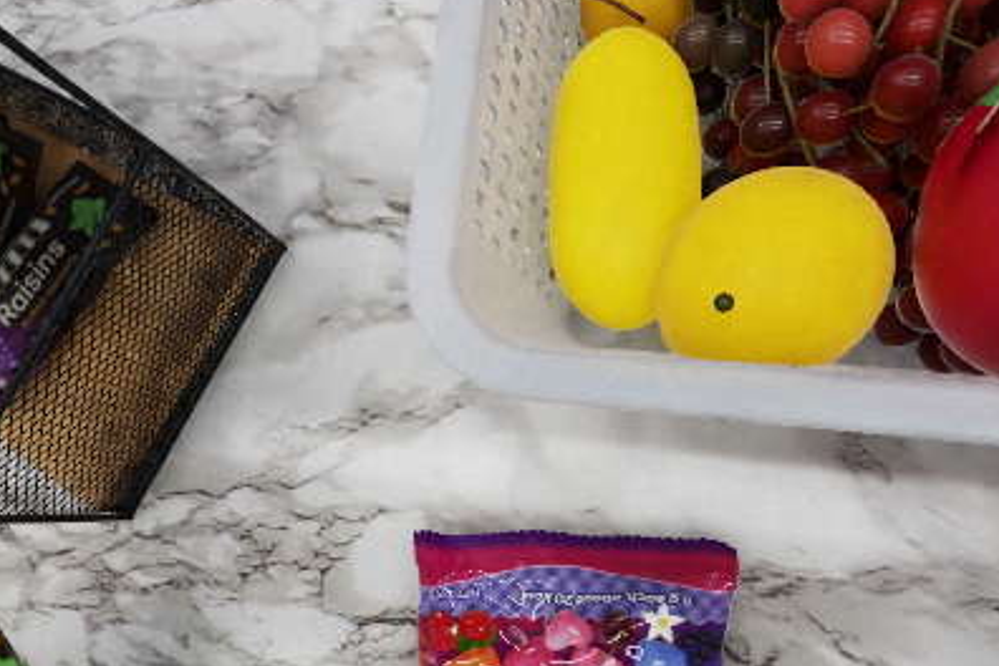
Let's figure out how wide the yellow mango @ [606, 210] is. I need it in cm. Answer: 5.4 cm
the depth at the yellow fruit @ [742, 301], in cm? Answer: 17.1 cm
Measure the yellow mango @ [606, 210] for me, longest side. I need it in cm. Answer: 11.1 cm
